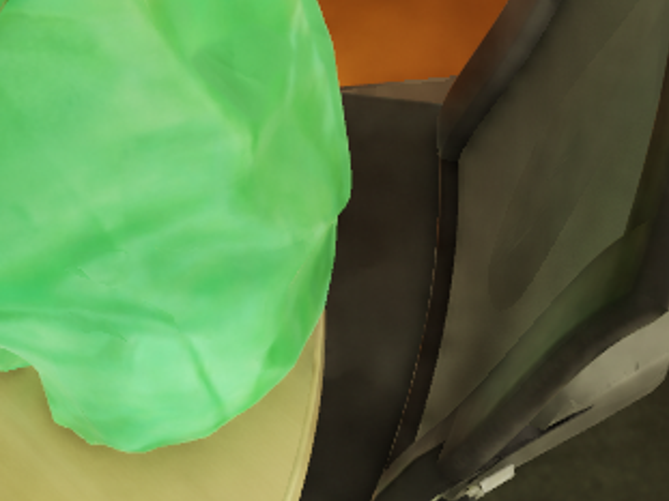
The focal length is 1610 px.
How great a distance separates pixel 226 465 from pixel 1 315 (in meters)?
0.167

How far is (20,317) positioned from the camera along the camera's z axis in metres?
0.882

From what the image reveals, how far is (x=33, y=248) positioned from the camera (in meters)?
0.853

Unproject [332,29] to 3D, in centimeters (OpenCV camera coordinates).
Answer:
(-0.2, -24.8, 179.7)

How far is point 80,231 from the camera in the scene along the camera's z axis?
0.853 metres

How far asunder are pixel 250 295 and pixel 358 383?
1.258 feet

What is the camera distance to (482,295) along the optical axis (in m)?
1.164

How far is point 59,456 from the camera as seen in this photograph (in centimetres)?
96.5

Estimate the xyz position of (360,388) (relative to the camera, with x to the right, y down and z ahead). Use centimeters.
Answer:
(2.0, 10.8, 125.6)

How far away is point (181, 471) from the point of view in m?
0.954

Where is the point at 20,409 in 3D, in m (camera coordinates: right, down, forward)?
(-0.193, 0.098, 0.983)

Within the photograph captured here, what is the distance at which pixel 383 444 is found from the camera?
4.034 feet

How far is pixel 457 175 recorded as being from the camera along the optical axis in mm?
1332

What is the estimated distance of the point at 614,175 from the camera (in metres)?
0.921
